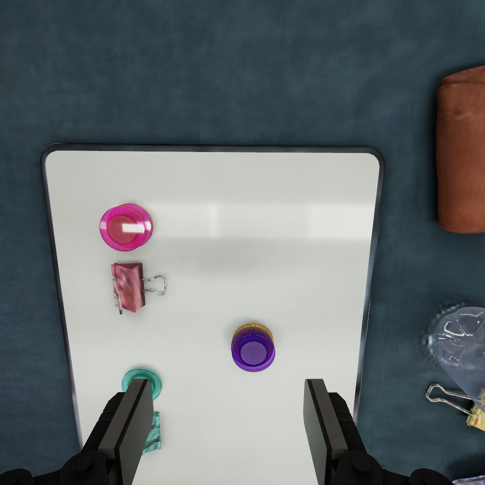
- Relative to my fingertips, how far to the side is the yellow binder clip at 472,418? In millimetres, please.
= 184 to the right
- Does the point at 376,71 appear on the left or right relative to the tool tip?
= right
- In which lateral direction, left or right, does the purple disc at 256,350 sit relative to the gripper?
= right
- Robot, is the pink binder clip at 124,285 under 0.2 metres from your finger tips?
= yes
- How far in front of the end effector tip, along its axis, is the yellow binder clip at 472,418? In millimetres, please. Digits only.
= 103
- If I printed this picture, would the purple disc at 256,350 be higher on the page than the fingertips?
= yes
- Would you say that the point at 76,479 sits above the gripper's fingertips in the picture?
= no
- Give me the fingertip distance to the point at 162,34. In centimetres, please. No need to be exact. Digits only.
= 21
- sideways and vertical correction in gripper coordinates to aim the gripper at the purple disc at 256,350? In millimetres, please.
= 16 to the right; 35 down
